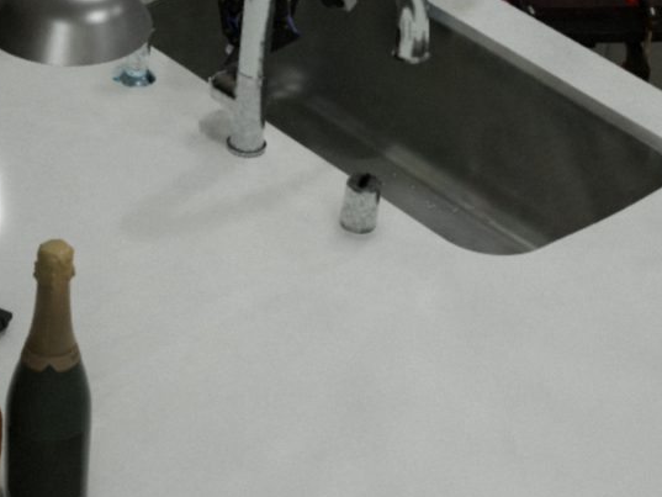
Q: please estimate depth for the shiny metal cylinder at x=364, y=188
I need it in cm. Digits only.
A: 280
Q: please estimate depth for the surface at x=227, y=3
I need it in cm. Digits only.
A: 308
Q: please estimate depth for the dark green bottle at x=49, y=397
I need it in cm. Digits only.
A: 227
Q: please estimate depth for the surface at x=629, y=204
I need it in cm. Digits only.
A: 316
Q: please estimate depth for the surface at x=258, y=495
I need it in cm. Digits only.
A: 243
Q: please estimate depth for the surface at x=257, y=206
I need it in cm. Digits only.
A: 286
